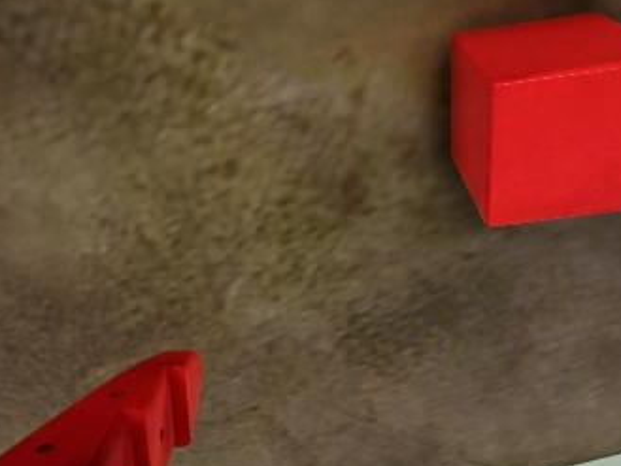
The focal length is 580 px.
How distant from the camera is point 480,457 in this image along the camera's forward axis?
0.817ft

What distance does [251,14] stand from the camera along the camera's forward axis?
14.7 cm

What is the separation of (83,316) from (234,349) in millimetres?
53

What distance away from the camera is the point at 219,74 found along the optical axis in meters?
0.155

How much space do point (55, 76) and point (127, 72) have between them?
0.062ft

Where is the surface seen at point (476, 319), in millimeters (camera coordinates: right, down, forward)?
(59, 31, 205)

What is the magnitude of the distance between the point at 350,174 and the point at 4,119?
9.6cm

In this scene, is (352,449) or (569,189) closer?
(569,189)

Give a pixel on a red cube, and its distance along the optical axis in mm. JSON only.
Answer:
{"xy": [593, 85], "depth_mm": 119}

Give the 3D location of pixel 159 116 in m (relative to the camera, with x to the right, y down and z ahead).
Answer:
(-0.041, -0.032, 0.161)

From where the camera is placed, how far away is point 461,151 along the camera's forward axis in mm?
154

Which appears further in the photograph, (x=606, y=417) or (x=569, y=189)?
(x=606, y=417)

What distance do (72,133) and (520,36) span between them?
12.0cm

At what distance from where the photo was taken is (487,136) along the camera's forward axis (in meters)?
0.126

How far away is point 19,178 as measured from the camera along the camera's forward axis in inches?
6.73

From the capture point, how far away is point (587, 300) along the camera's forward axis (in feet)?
0.661

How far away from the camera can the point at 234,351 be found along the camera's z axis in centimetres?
21.1
